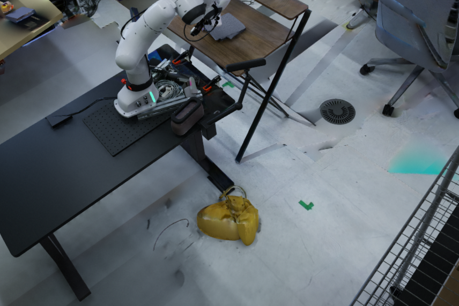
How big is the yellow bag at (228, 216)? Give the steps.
Physical span ≈ 29.3 cm
Endpoints: (216, 202), (250, 244)
Span in pixels = sqrt((250 - 216)^2 + (244 - 202)^2) = 54 px
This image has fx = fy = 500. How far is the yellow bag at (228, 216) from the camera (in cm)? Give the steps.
Distance = focal length * physical span / span in pixels = 500 * 29.3 / 54 = 271.3 cm
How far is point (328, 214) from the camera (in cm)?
274.8
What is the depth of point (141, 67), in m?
2.26
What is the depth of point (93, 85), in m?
3.66
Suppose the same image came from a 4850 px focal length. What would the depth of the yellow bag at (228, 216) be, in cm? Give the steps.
Distance = focal length * physical span / span in pixels = 4850 * 29.3 / 54 = 2631.6 cm
